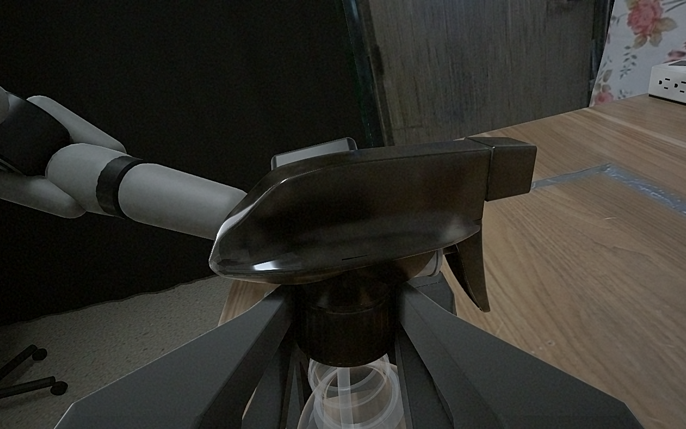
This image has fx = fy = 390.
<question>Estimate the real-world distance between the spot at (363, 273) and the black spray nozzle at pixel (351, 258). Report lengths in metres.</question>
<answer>0.006 m</answer>
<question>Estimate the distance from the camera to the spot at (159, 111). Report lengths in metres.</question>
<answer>1.706 m</answer>
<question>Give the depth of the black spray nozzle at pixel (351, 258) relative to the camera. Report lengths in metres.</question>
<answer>0.097 m</answer>
